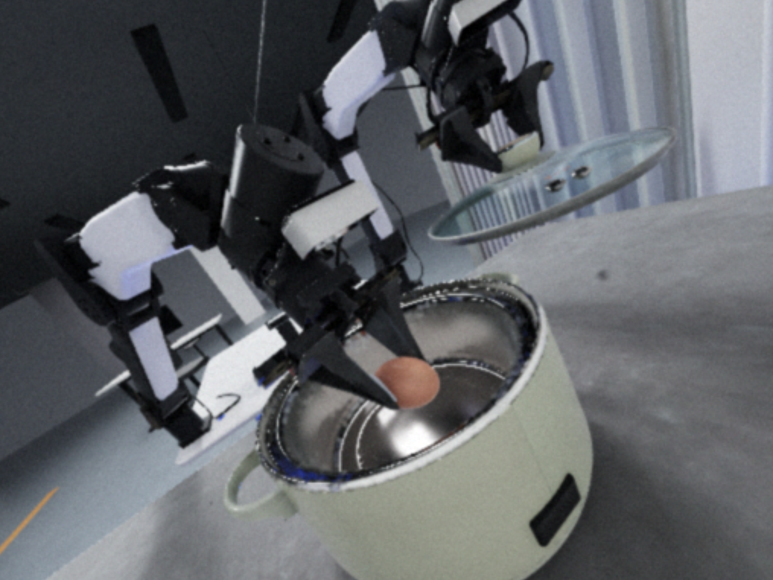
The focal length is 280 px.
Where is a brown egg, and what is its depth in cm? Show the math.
Position in the image: (417, 379)
Opposite edges: (394, 359), (428, 403)
Size in pixels = √((428 - 394)² + (403 - 359)²) = 56 px
True size ≈ 4.3 cm
Depth = focal length · true size / size in pixels = 280 · 4.3 / 56 = 21.5 cm
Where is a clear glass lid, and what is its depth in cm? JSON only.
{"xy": [522, 184], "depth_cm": 27.9}
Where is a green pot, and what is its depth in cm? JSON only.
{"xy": [508, 469], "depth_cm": 13.7}
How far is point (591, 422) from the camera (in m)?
0.241
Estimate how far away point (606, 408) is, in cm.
24.4
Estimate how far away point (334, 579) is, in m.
0.237
